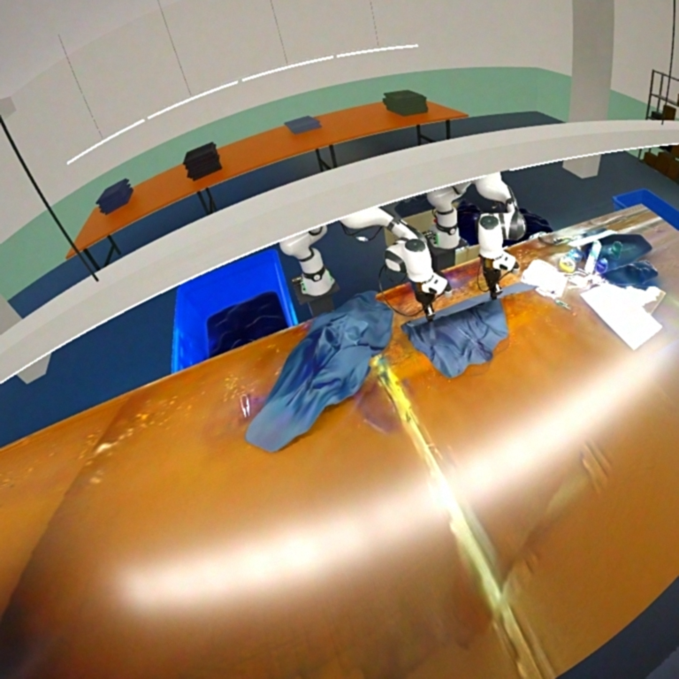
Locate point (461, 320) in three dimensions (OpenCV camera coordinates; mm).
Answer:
(566, -88, 1556)

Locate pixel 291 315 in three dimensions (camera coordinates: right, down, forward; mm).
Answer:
(-270, -136, 1952)

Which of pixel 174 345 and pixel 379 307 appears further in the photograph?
pixel 174 345

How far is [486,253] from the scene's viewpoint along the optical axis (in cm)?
113.0

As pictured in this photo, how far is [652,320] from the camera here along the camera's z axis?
132.1 cm

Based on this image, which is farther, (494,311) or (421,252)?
(494,311)

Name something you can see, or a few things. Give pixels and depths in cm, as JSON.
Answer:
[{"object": "crumpled blue garment", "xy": [326, 359], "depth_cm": 147.6}, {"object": "large white sheet", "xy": [629, 330], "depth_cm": 132.4}, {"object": "folded dark blue fabric", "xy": [643, 276], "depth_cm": 145.7}, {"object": "partly covered sheet", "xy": [644, 301], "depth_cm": 140.5}]

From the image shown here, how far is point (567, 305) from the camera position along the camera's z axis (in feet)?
4.887

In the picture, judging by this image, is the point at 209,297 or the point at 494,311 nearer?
the point at 494,311

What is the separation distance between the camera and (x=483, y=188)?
1.221m

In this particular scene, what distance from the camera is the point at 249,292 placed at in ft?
8.466

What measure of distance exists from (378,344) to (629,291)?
1.465 meters

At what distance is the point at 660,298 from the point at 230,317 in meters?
2.799

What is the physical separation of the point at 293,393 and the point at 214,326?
130.3cm

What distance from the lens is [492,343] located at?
1445 millimetres

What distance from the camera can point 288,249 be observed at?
156.6 centimetres

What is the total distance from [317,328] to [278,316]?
2.677ft

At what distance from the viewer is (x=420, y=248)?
109.3cm
